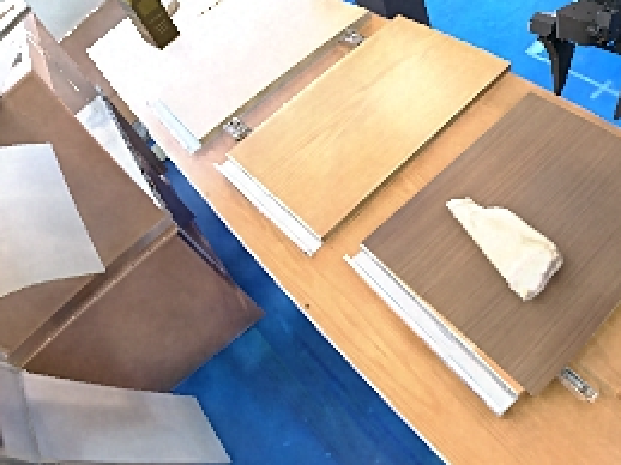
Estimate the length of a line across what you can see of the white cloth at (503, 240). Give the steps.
Real size: about 7.6 cm
Edges: (484, 255), (525, 223)
Size in the image = sqrt((525 - 484)^2 + (255 - 223)^2) = 52 px
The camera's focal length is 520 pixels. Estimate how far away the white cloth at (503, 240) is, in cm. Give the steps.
Depth = focal length * real size / size in the image = 520 * 7.6 / 52 = 76.0 cm
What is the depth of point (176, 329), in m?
1.41
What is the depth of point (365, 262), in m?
0.83
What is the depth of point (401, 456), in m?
1.23
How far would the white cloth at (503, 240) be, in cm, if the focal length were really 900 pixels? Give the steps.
Depth = focal length * real size / size in the image = 900 * 7.6 / 52 = 131.5 cm
